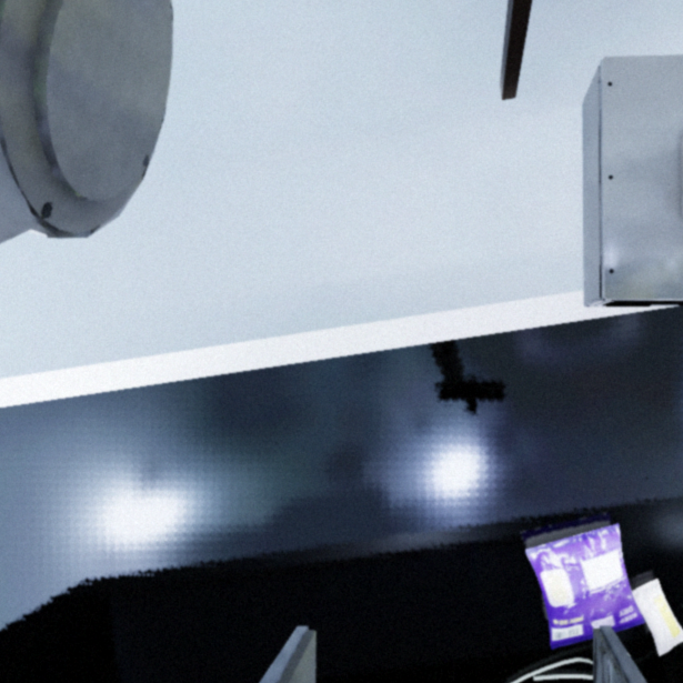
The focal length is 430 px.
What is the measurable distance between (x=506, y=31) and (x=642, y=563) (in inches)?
47.92

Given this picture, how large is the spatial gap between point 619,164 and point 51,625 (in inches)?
48.31

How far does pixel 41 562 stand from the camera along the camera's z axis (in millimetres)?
733

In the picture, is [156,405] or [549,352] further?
[156,405]

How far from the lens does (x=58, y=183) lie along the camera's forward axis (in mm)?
116

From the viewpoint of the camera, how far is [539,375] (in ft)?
1.70

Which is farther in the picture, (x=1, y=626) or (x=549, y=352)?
(x=1, y=626)

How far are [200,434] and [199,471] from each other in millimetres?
50

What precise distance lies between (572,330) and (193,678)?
690 mm

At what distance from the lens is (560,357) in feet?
1.67

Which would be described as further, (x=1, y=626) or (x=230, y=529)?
(x=1, y=626)

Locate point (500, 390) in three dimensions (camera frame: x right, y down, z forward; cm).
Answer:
(22.3, 6.5, 53.3)

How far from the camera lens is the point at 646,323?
1.547 feet

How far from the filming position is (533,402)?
0.52 metres

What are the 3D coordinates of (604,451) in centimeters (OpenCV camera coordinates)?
(35.3, 14.5, 48.7)

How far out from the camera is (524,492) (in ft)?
1.71

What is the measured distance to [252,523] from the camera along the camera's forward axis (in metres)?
0.64
